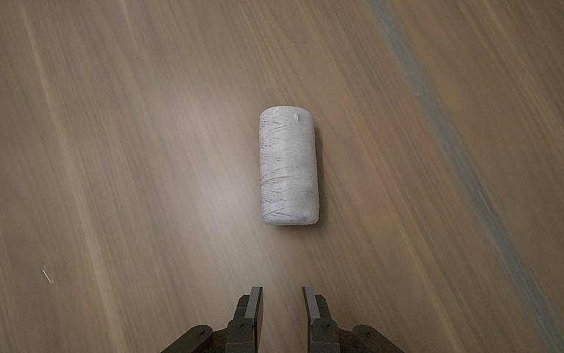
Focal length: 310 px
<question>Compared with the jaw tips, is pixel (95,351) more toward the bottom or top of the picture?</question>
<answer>Bottom</answer>
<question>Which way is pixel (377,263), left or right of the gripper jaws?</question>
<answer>Right</answer>
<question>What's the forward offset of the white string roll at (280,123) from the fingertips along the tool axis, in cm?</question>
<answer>Around 7.6 cm</answer>
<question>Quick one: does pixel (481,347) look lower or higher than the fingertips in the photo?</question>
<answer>Lower</answer>
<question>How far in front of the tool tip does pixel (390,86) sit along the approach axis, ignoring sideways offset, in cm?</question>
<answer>Around 13.3 cm</answer>
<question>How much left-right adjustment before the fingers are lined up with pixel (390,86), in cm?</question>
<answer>10.7 cm right</answer>
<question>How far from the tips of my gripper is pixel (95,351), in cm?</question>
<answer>Around 21.0 cm</answer>
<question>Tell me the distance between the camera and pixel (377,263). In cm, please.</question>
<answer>Around 28.0 cm</answer>
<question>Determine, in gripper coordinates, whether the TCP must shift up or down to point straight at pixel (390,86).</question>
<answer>Up</answer>
